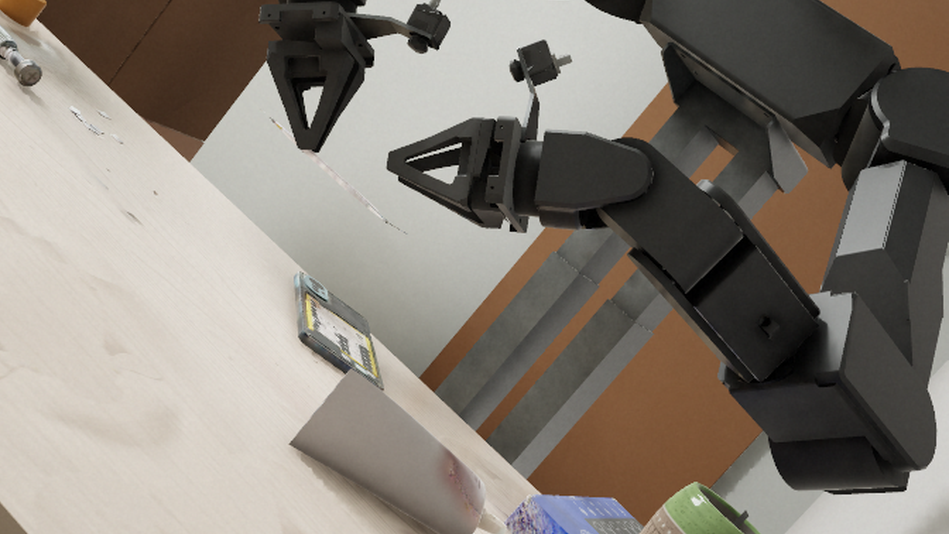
spatial distance the grey glue tube seen at (420, 461) to the opened smartphone seen at (317, 318): 24.9 cm
the grey glue tube seen at (420, 461) - width: 4.6 cm
closer one (the opened smartphone seen at (317, 318), the grey glue tube seen at (420, 461)): the grey glue tube
